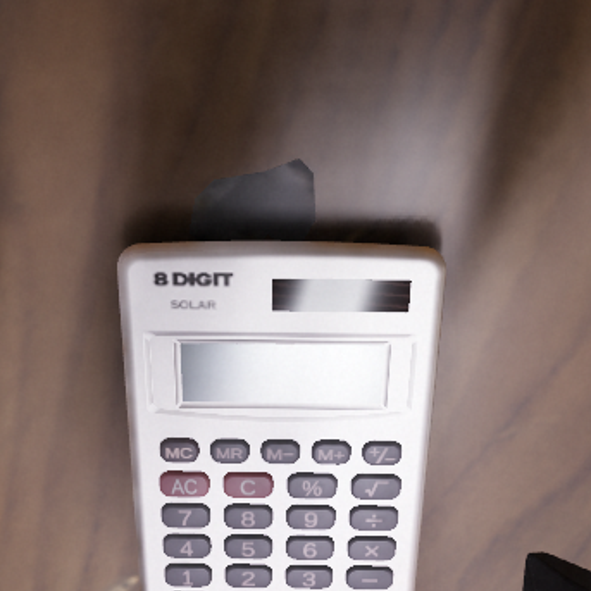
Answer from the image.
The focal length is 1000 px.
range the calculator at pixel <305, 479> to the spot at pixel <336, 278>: 4.2 cm
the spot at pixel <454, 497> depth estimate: 20.3 cm
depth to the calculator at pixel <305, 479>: 19.0 cm
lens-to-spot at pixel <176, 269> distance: 17.1 cm
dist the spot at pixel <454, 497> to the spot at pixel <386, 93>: 8.5 cm
